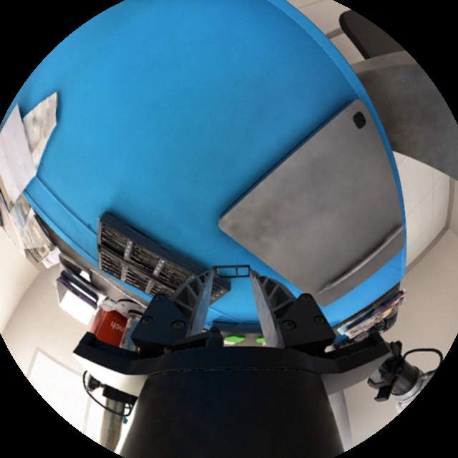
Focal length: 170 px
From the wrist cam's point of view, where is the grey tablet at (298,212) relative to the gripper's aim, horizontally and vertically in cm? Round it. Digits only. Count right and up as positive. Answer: (6, 5)
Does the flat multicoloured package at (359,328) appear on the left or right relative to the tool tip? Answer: right
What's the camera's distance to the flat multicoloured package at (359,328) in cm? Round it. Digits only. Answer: 29
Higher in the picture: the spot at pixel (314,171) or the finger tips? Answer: the spot at pixel (314,171)
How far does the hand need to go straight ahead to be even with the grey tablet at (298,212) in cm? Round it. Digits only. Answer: 1
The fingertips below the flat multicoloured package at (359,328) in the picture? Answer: no
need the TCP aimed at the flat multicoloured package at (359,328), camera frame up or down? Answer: down
